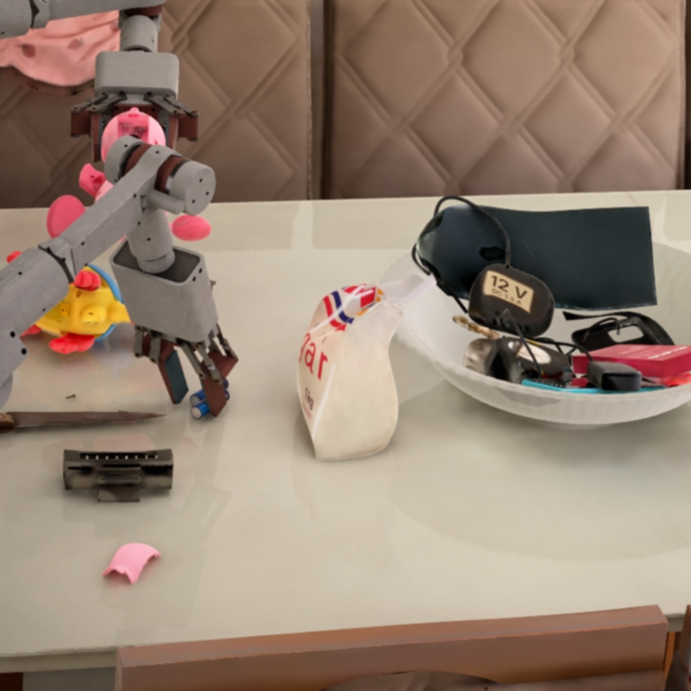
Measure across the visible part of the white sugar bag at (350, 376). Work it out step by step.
Physical size ≈ 17.4 cm
Edges: (327, 459), (376, 285)
Apparent size = sqrt((376 - 327)^2 + (459 - 285)^2) = 181 px
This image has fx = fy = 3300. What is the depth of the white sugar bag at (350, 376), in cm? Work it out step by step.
Distance from the camera = focal length * physical size / apparent size = 3300 * 17.4 / 181 = 317.2 cm
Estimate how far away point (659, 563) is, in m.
2.981
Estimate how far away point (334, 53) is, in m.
3.833
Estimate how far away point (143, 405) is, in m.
3.182
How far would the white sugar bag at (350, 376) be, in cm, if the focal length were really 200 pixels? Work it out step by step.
Distance from the camera = focal length * physical size / apparent size = 200 * 17.4 / 181 = 19.2 cm
